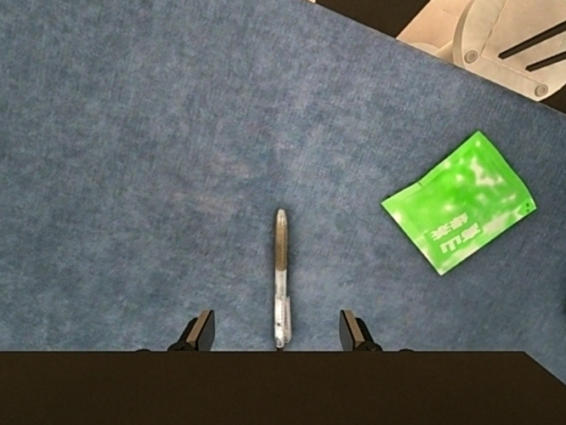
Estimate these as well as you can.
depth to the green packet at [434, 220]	25 cm.
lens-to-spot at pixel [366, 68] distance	24 cm.
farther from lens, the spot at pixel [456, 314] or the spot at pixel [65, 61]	The spot at pixel [456, 314].
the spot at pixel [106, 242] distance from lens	26 cm.
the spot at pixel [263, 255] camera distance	26 cm.
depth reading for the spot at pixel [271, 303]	27 cm.
